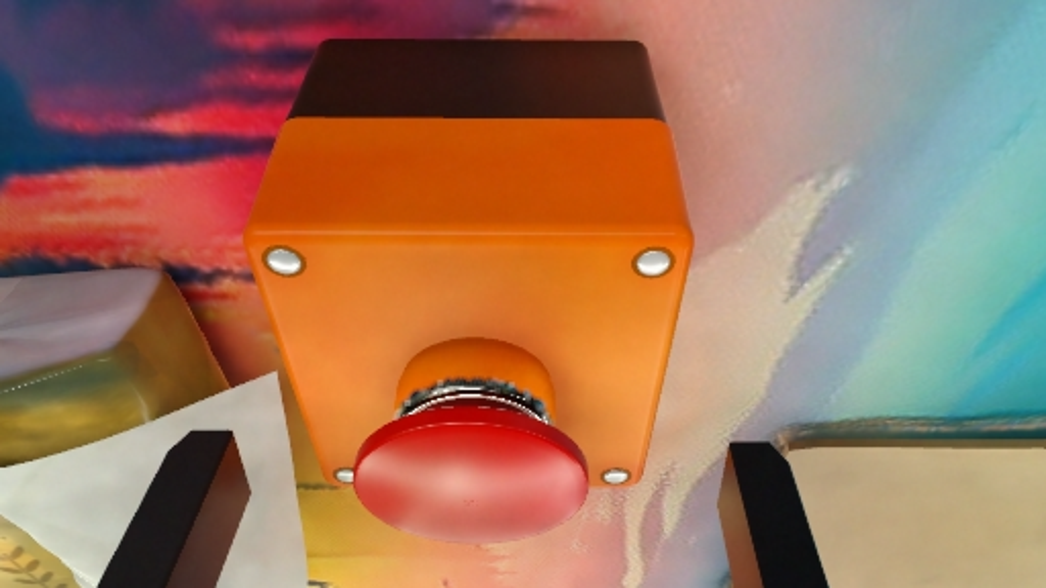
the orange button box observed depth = 5.2 inches
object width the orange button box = 2.7 inches
